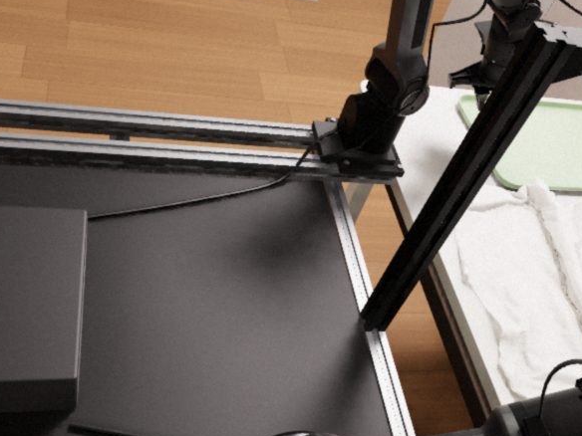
Give me the depth of the wire at column 239, row 191. Report lengths in m. Leave out the unit. 0.961
Depth to the point at column 436, row 101, please. Report lengths in m. Leave out the unit. 1.306
The point at column 83, row 224 and the point at column 62, row 345: which one is nearer to the camera? point at column 62, row 345
